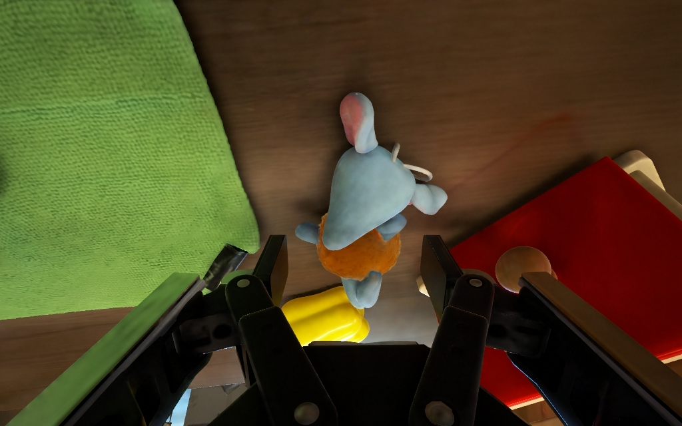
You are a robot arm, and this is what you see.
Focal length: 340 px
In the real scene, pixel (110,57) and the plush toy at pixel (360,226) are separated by 11.2 cm, point to point.
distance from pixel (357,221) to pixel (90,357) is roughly 9.6 cm
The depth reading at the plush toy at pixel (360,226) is 14.2 cm.
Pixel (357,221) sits 14.1 cm from the camera.
